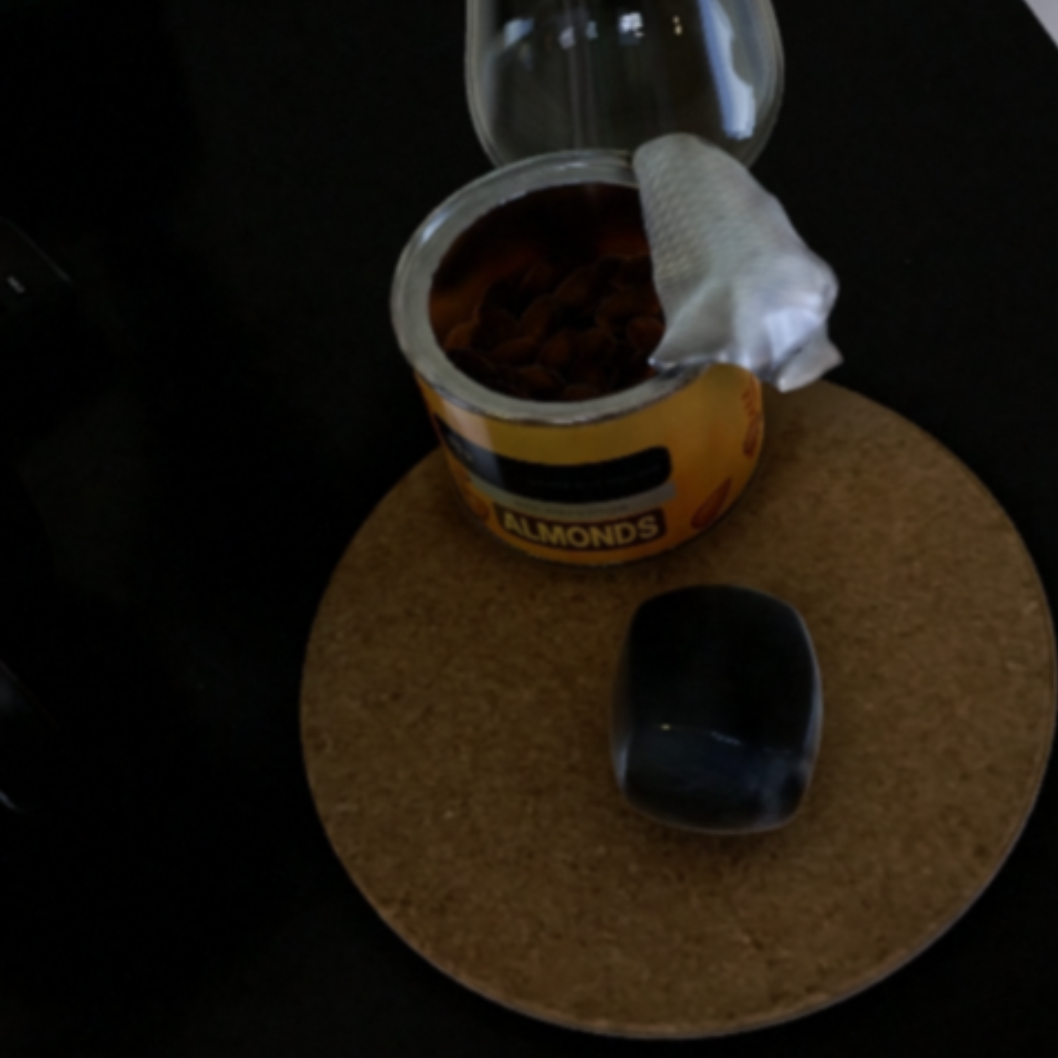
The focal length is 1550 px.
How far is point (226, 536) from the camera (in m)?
0.422
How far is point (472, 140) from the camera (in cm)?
50.0
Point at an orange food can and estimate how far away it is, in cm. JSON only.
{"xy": [567, 470], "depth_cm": 35.7}
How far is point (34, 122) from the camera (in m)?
0.526
